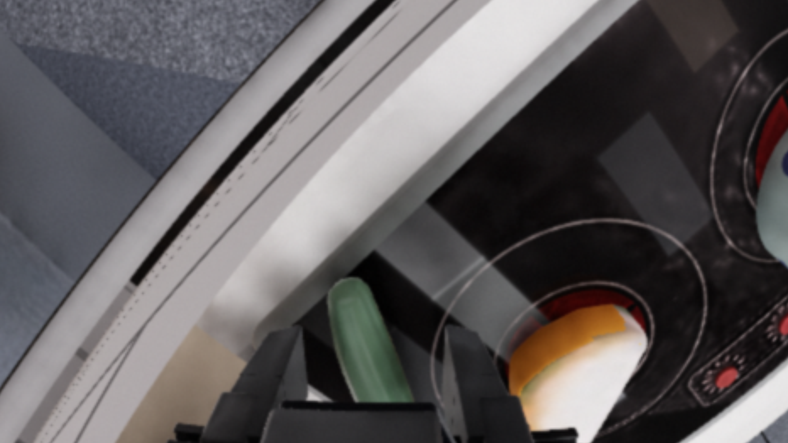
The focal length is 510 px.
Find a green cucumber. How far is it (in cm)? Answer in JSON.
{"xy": [355, 320], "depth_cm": 14.3}
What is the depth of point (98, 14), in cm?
60.4
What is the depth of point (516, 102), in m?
0.135
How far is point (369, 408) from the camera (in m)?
0.080
